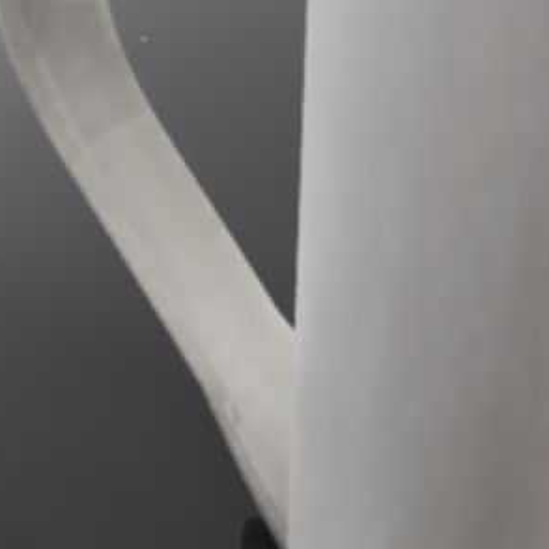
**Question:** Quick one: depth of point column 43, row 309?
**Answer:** 246 millimetres

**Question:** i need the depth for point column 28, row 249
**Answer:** 263 millimetres

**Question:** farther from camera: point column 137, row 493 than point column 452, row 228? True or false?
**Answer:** true

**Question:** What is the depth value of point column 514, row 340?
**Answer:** 81 millimetres

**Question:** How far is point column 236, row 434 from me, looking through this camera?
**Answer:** 146 millimetres

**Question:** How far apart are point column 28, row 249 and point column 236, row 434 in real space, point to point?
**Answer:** 128 millimetres

